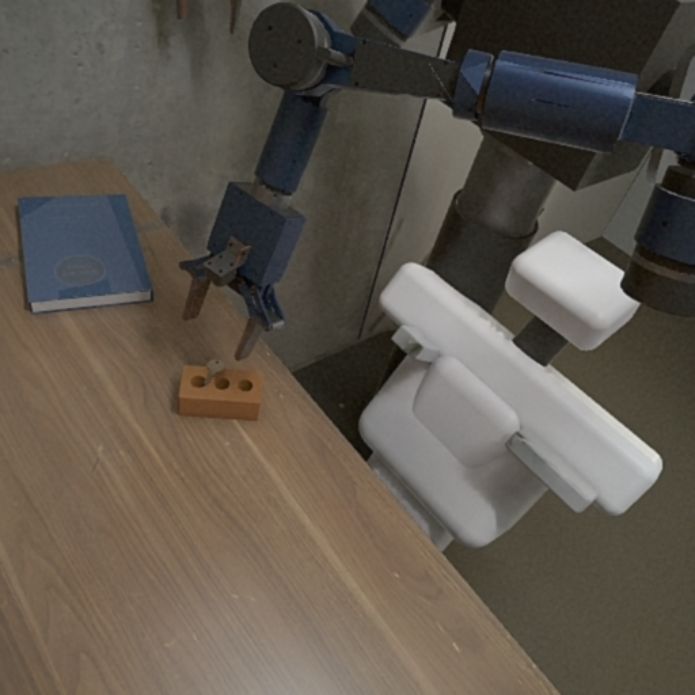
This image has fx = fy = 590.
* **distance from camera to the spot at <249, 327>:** 661 millimeters.
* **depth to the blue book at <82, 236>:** 895 millimeters.
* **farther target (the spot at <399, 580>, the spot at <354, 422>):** The spot at <354, 422>.
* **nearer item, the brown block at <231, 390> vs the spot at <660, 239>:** The spot at <660, 239>.
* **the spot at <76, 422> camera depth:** 703 millimeters.
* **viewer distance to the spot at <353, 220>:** 1698 millimeters.
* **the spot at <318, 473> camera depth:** 728 millimeters.
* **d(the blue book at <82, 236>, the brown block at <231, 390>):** 375 millimeters.
